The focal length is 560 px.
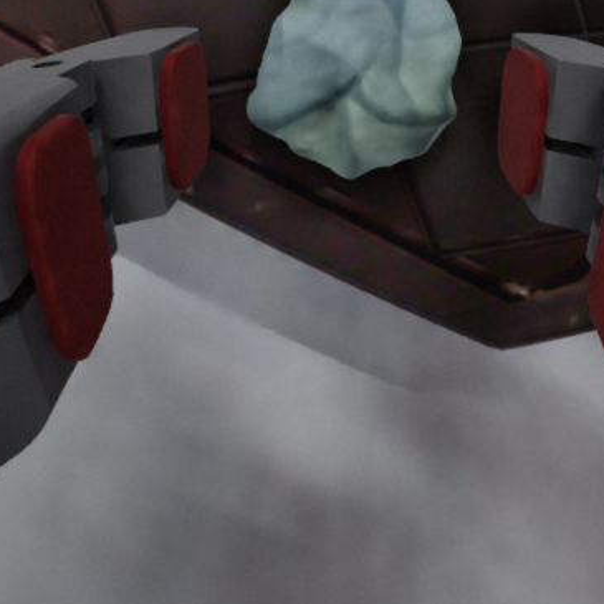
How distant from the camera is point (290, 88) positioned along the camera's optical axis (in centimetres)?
13.5

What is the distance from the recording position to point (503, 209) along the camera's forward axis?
0.166 meters

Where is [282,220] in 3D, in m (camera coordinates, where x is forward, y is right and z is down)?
(0.174, -0.006, -0.025)

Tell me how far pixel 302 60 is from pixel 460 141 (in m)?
0.054

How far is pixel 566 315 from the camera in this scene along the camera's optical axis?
0.185 meters

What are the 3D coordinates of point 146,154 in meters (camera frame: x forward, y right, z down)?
(0.108, -0.032, -0.028)

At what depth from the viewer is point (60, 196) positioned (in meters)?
0.065

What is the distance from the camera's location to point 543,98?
0.317 feet

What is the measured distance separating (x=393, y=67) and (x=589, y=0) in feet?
0.211

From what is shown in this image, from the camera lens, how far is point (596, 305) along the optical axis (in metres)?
0.075

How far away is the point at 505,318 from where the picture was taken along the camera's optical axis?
0.188 meters

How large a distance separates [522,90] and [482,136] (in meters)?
0.047

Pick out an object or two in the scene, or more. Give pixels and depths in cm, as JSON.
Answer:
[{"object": "crumpled light blue cloth", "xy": [328, 70], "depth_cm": 13.0}]

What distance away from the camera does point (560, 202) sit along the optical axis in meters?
0.104
